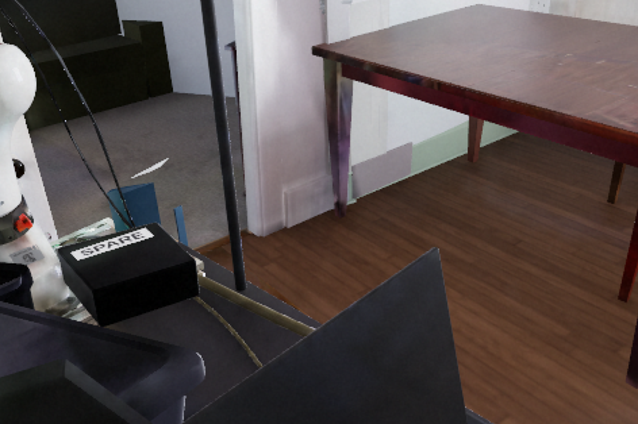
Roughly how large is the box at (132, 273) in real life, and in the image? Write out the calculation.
Real size ~ 15.4 cm
Edge pixels: (70, 290), (193, 257)
Apparent size = sqrt((193 - 70)**2 + (290 - 257)**2) = 127 px
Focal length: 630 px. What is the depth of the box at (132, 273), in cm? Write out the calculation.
Depth = focal length * real size / apparent size = 630 * 15.4 / 127 = 76.4 cm
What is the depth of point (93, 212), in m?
3.031
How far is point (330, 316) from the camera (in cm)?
221.4
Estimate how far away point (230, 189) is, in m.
0.938
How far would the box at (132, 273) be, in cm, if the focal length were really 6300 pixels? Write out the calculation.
Depth = focal length * real size / apparent size = 6300 * 15.4 / 127 = 763.9 cm
